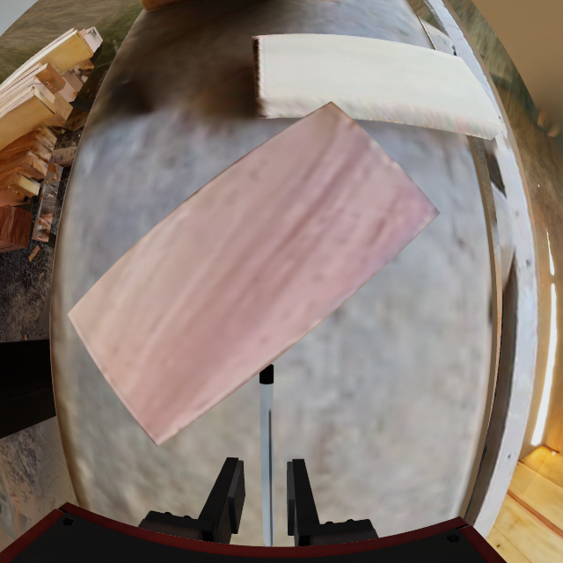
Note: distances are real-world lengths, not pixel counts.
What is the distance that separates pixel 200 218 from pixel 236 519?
0.461ft

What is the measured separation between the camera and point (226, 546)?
0.198ft

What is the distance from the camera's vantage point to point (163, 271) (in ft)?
0.374

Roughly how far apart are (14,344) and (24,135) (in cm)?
48.8

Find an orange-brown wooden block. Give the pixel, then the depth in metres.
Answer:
(44, 137), 0.395 metres

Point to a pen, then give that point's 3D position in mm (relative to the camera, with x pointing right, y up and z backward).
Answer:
[268,510], at (-8, -143, -135)

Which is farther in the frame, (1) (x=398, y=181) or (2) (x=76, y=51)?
(2) (x=76, y=51)

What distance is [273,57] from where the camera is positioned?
151 millimetres

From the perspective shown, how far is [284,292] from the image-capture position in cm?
11.3

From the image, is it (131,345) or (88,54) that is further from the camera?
(88,54)

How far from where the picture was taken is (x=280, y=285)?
0.371ft

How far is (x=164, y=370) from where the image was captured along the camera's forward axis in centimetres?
11.0

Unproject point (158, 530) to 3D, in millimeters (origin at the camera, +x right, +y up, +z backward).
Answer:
(-43, -87, -65)

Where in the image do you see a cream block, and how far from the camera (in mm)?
(365, 71), 150 mm

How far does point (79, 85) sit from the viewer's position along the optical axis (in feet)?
1.452

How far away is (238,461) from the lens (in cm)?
13.4

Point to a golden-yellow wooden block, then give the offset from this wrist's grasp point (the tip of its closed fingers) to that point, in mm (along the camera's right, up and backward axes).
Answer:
(59, 60), offset (-485, 605, -213)

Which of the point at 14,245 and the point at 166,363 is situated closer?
the point at 166,363

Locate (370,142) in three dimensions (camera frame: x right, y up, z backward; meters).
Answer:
(0.043, 0.066, -0.120)

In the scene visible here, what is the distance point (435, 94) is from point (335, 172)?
123 millimetres

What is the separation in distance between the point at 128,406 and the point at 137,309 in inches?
1.82
